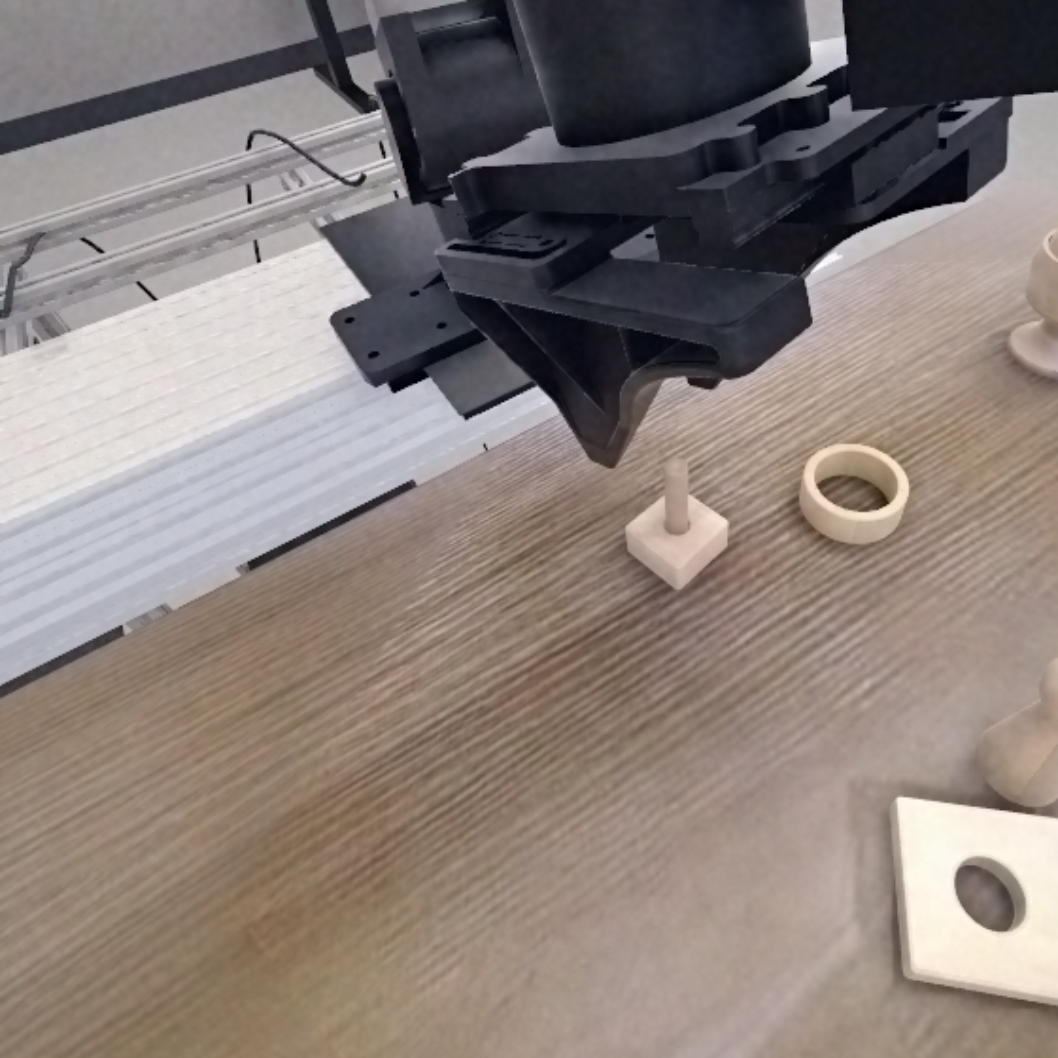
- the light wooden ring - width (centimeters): 3.9
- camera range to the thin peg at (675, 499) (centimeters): 25.3
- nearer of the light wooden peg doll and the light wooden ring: light wooden peg doll
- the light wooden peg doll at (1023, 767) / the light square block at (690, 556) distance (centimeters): 11.9
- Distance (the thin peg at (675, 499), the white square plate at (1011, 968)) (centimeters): 15.7
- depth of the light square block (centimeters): 26.1
